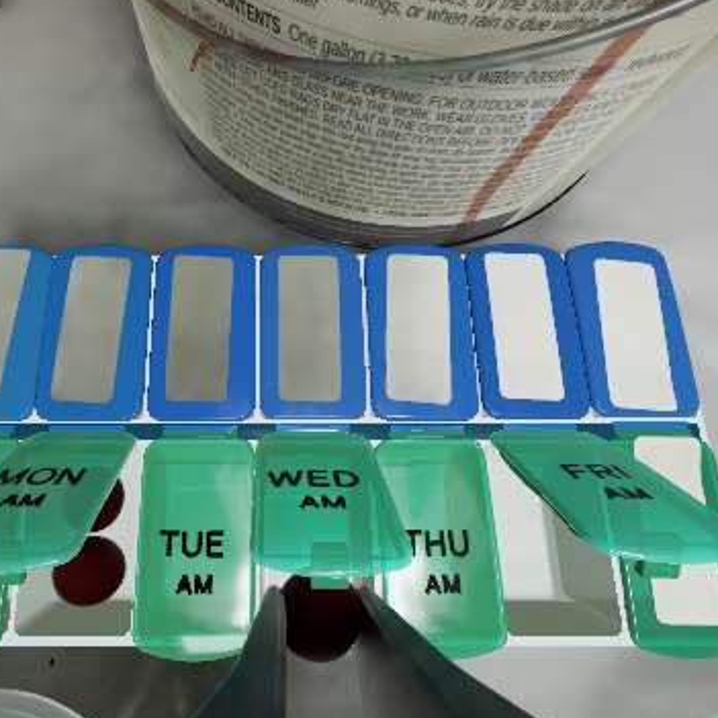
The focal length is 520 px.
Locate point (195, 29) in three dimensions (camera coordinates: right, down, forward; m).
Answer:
(-0.033, -0.067, 0.093)

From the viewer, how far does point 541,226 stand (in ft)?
0.585

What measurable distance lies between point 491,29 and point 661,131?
0.462 feet

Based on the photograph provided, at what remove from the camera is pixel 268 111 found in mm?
109

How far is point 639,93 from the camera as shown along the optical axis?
0.355 ft

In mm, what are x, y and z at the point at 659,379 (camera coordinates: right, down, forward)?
(67, 2, 139)

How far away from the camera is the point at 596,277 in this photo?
0.141m

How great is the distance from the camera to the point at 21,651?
0.131m

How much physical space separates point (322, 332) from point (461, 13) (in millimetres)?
71

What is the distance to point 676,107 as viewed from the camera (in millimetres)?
194

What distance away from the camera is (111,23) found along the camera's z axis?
16.2 centimetres

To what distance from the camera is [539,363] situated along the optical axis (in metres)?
0.134

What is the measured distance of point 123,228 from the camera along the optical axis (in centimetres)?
15.2

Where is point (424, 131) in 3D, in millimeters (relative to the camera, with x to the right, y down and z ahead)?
(12, -47, 106)

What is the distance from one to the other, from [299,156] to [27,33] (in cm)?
12.9
